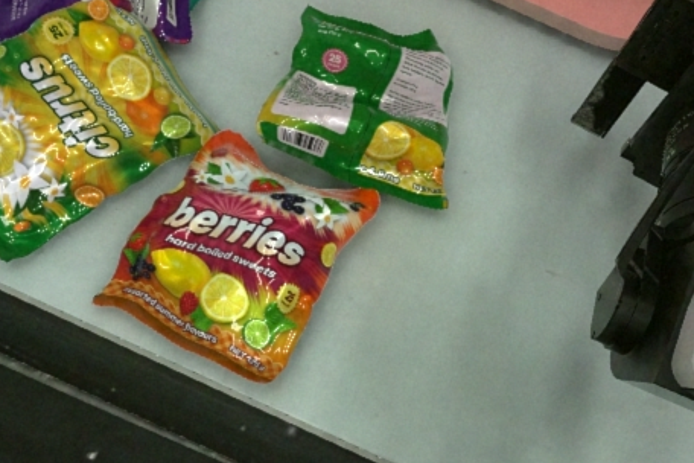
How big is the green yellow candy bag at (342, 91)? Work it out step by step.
True span: about 12.3 cm
Edges: (284, 74), (448, 124)
Span in pixels = sqrt((448 - 284)^2 + (124 - 74)^2) = 171 px
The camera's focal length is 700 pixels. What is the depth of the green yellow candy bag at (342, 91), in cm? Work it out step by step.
Depth = focal length * true span / span in pixels = 700 * 12.3 / 171 = 50.4 cm
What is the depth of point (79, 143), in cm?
45.5
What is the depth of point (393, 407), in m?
0.44
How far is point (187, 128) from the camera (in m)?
0.48
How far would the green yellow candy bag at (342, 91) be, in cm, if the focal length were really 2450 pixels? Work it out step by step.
Depth = focal length * true span / span in pixels = 2450 * 12.3 / 171 = 176.2 cm
